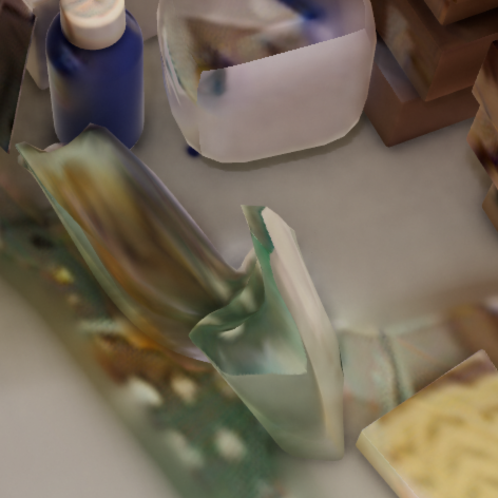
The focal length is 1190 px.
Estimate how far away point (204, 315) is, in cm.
73.0
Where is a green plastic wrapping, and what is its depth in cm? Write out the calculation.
Pixel: (271, 340)
Opposite edges: (55, 143), (343, 385)
Apparent span = √((343 − 55)² + (385 − 143)²) = 376 px
True span ≈ 22.9 cm
Depth = focal length × true span ÷ apparent span = 1190 × 22.9 ÷ 376 = 72.5 cm
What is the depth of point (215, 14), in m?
0.70
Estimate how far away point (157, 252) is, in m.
0.74
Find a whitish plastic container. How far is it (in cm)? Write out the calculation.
Pixel: (246, 34)
Opposite edges: (160, 58), (373, 58)
Apparent span = 373 − 160 = 213 px
True span ≈ 12.8 cm
Depth = focal length × true span ÷ apparent span = 1190 × 12.8 ÷ 213 = 71.5 cm
